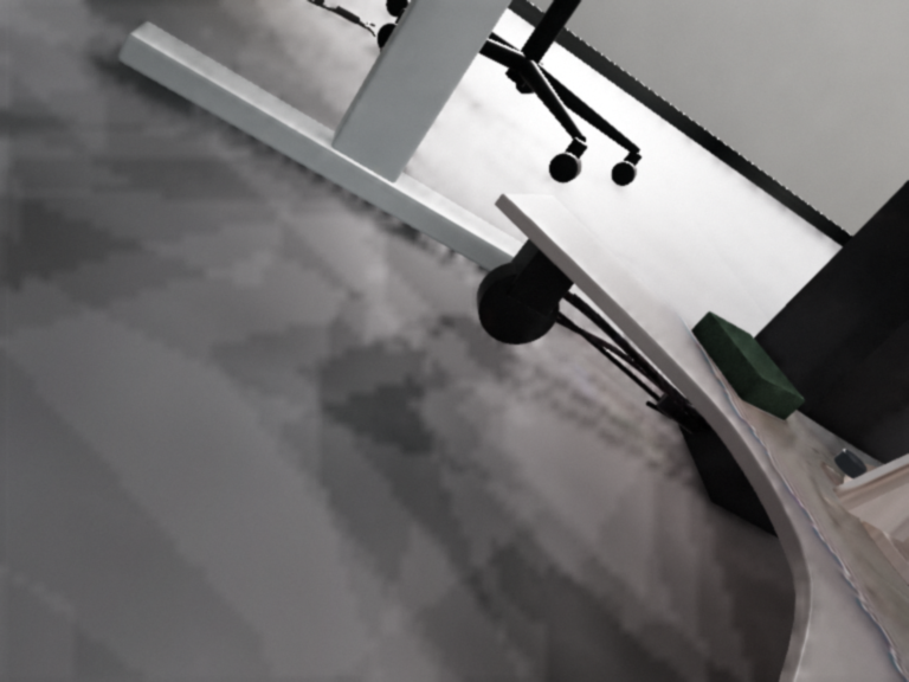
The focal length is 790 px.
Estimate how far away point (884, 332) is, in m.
0.696
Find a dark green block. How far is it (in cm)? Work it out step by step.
Pixel: (726, 347)
Edge pixels: (704, 316), (787, 417)
Apparent size = √((787 − 704)² + (417 − 316)²) = 131 px
Actual size ≈ 11.3 cm
Depth = focal length × actual size / apparent size = 790 × 11.3 / 131 = 68.1 cm
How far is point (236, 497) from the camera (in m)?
0.431
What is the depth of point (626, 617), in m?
0.556
